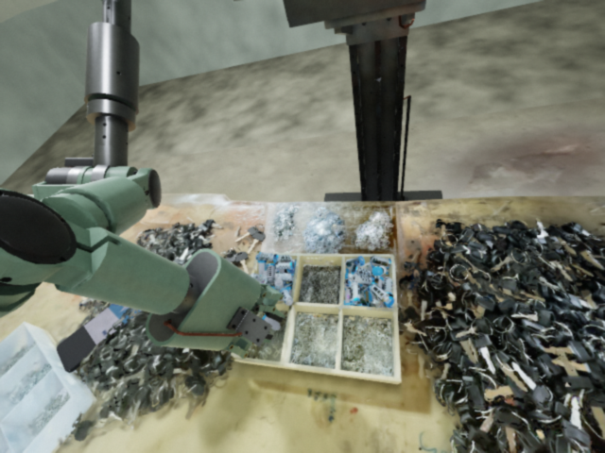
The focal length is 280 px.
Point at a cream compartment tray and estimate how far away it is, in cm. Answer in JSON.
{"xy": [391, 311], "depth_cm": 40.5}
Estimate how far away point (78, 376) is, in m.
0.49
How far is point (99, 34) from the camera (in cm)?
42.9
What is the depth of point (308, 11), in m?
0.45
